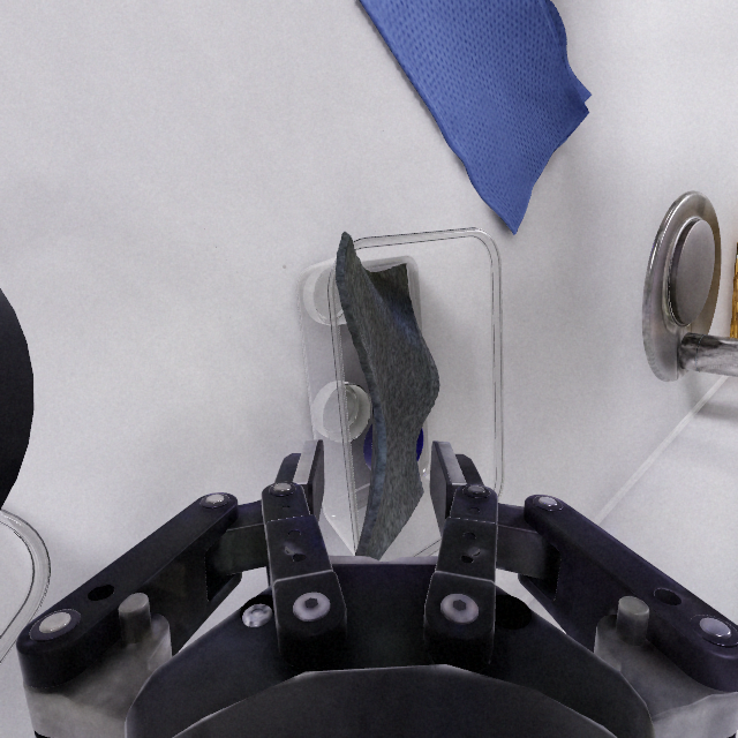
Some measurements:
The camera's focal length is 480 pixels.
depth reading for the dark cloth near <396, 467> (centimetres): 25.5
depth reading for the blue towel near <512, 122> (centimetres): 32.2
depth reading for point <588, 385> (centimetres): 45.5
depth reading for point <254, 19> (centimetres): 20.9
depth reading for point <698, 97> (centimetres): 51.1
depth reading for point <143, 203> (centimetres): 19.2
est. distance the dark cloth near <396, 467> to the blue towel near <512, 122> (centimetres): 24.2
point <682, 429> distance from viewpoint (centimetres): 62.7
